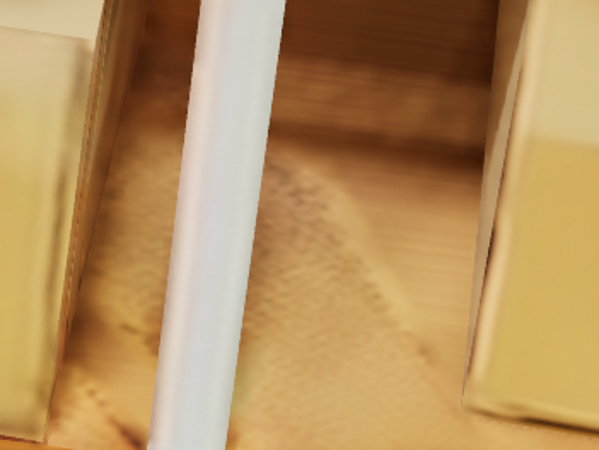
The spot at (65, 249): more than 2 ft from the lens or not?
Yes
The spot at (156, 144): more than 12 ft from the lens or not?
No
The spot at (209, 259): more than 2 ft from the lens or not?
Yes
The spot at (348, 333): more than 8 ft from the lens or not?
No
